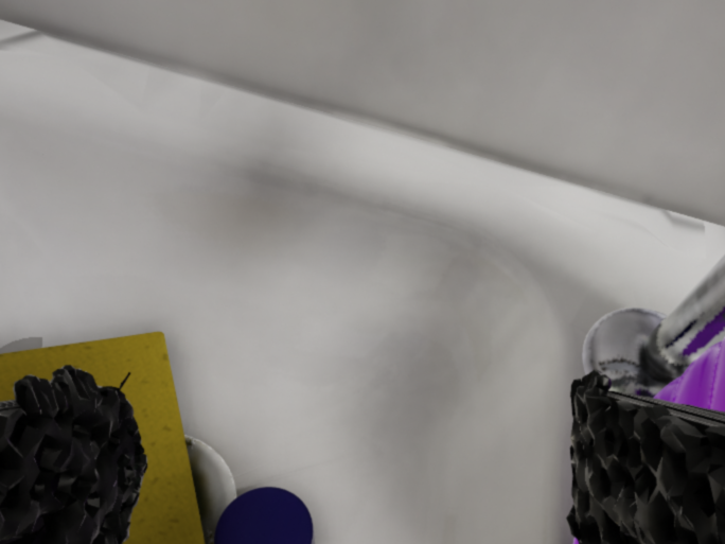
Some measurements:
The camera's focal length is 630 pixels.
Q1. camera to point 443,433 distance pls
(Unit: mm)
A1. ~292 mm

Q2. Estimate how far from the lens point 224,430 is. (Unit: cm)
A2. ~30.2 cm

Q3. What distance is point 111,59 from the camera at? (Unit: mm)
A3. ~306 mm

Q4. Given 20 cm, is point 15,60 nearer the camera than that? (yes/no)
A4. No

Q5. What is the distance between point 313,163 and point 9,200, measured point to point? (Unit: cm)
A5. ~14.4 cm

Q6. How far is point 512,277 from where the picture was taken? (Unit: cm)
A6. ~27.1 cm

